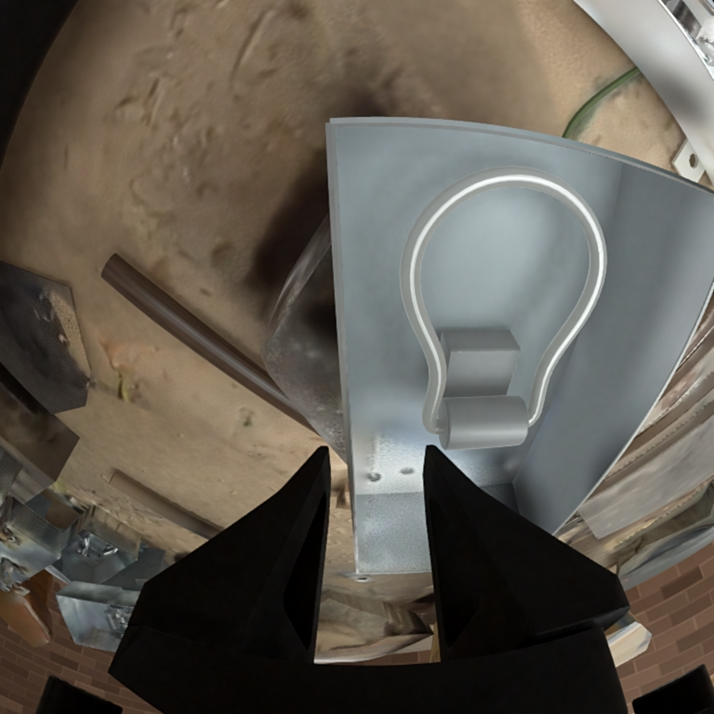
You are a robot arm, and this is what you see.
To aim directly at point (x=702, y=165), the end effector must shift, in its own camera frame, up.
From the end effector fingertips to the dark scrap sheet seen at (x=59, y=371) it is 0.287 meters.
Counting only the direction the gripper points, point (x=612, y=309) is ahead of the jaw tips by 0.017 meters.
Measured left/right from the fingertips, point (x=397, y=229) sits 0.005 meters right.
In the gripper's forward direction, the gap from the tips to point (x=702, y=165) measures 0.084 meters.
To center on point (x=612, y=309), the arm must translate right.
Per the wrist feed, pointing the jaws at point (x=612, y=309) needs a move up.
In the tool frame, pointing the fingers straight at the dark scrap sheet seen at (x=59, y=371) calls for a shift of 0.265 meters left and 0.032 meters down.
